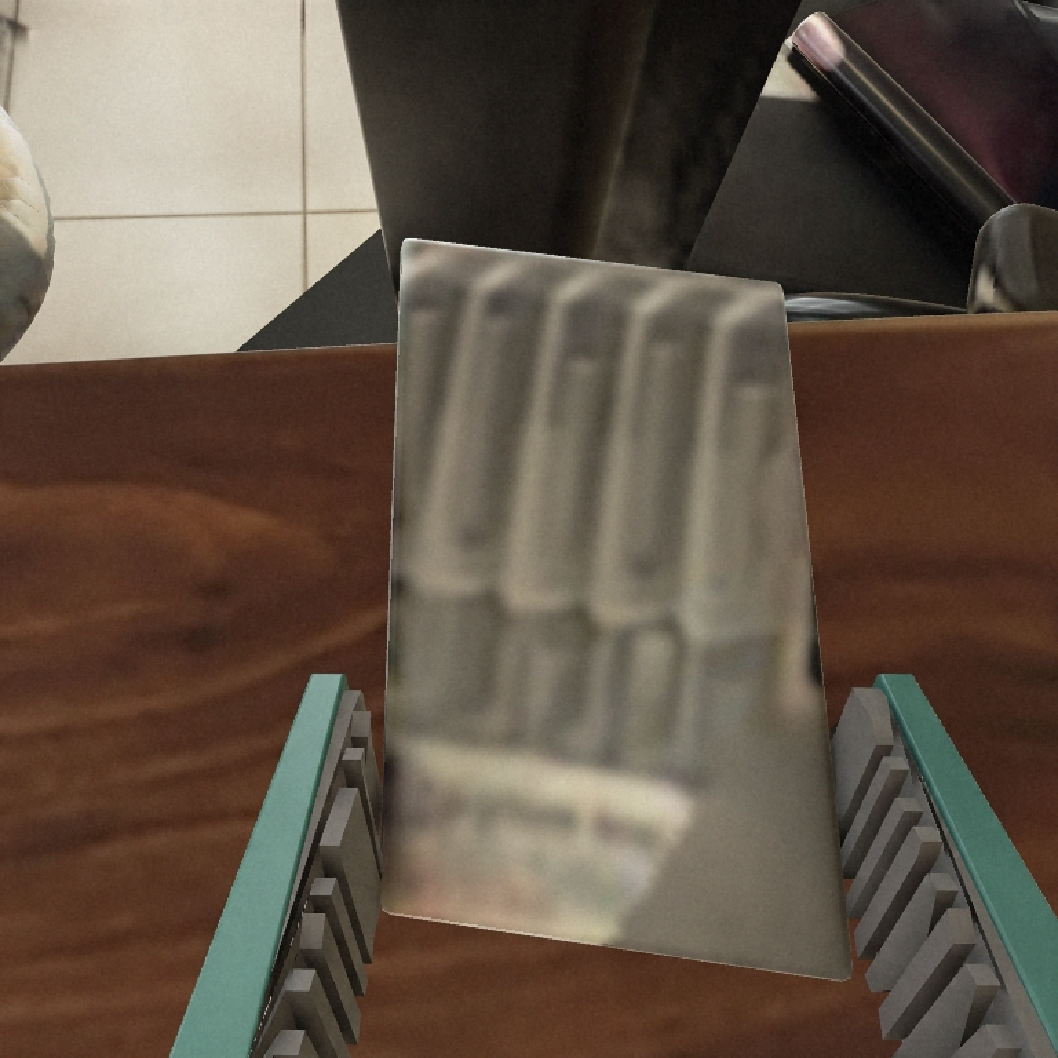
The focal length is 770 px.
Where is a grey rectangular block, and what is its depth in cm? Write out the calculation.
Pixel: (571, 511)
Opposite edges: (614, 947), (638, 266)
Apparent size = sqrt((638 - 614)**2 + (947 - 266)**2) = 681 px
Real size ~ 9.1 cm
Depth = focal length * real size / apparent size = 770 * 9.1 / 681 = 10.3 cm
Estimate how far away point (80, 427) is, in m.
0.197
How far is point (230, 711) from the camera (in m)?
0.182
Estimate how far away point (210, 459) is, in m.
0.197
